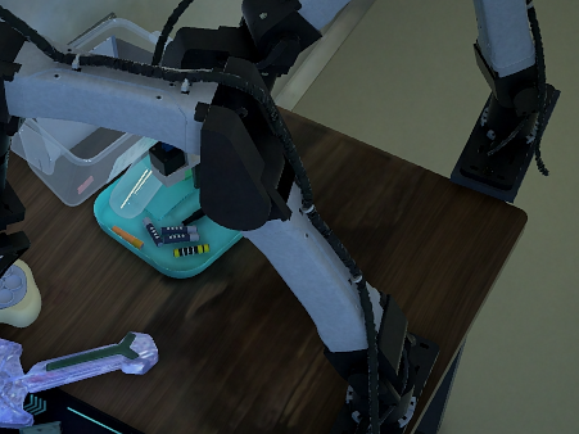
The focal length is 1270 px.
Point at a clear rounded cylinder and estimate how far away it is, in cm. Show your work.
Location: (140, 179)
Edges: (123, 174), (152, 196)
Apparent size = √((152 - 123)² + (196 - 174)²) = 36 px
True size ≈ 4.4 cm
Distance = focal length × true size / apparent size = 1270 × 4.4 / 36 = 155.2 cm
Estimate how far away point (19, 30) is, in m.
1.061
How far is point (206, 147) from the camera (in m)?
1.056
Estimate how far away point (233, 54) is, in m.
1.371
